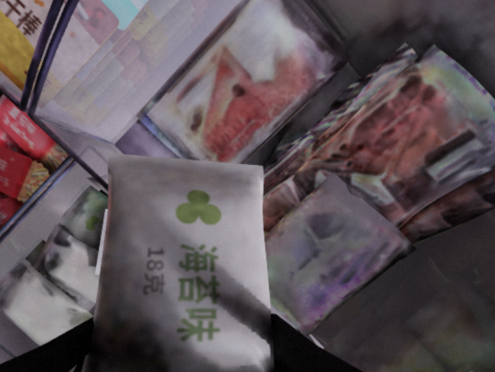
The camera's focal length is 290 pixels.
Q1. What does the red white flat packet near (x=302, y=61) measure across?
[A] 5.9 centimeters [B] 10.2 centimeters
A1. [B]

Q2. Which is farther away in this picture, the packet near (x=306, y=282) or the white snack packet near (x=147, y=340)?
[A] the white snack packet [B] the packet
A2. [B]

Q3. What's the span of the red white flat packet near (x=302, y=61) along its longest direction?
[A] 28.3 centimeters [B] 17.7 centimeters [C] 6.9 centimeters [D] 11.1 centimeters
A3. [B]

